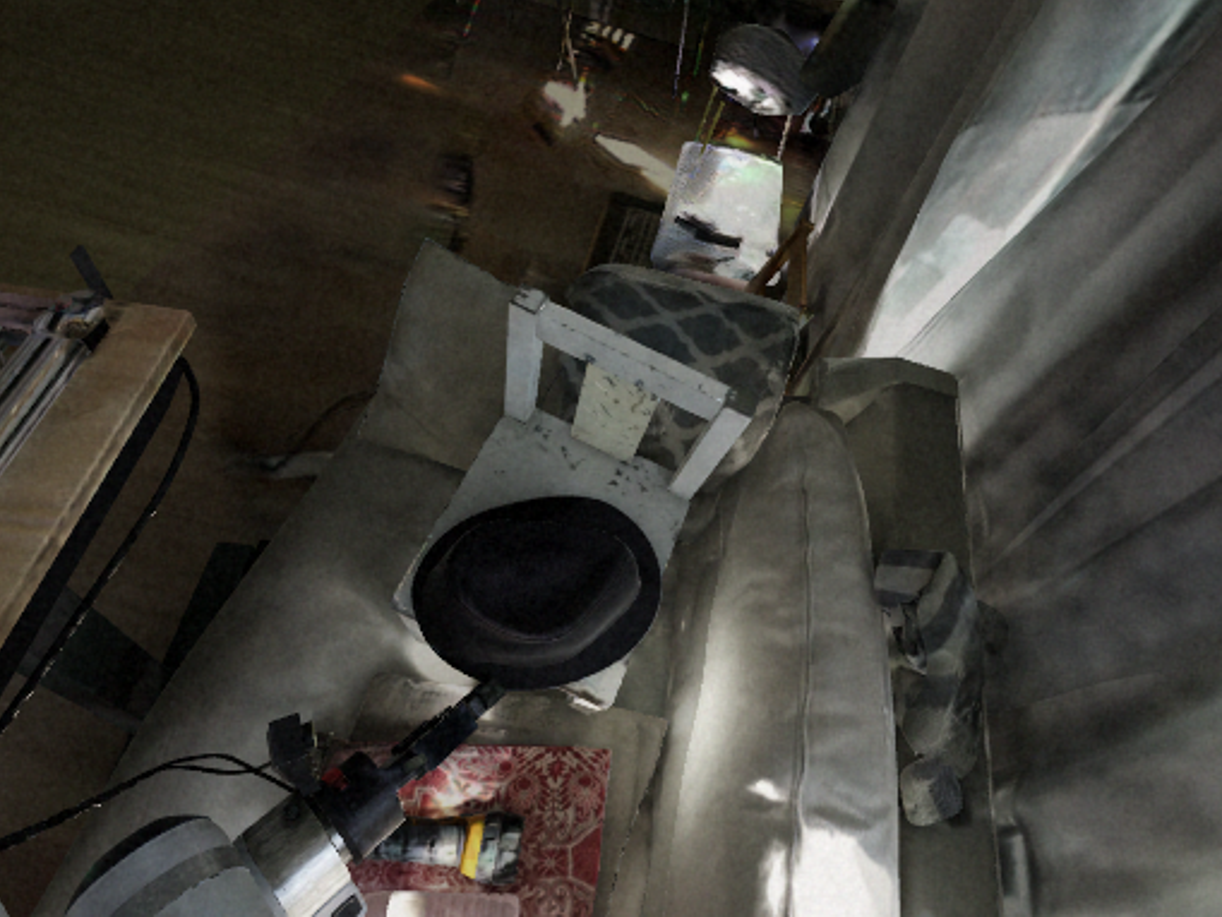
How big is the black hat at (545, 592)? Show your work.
Physical size ≈ 27.0 cm
Opposite edges: (418, 624), (658, 564)
Apparent size = √((658 − 418)² + (624 − 564)²) = 247 px
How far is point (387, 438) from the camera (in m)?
1.09
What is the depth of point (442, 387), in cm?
106.9
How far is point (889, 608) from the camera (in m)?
0.77
